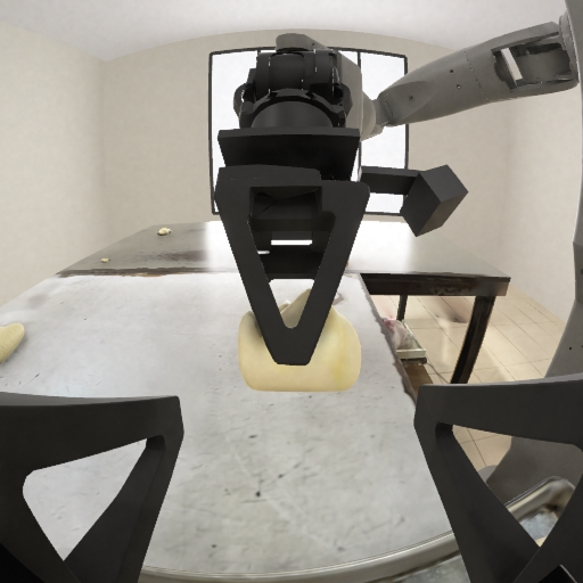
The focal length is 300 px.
- depth order the spot at pixel (319, 124) vs the spot at pixel (167, 404) - farther: The spot at pixel (319, 124)
- the spot at pixel (553, 482) distance from viewpoint: 15.6 cm
- nearer item, the spot at pixel (284, 197) vs the spot at pixel (468, 561): The spot at pixel (468, 561)
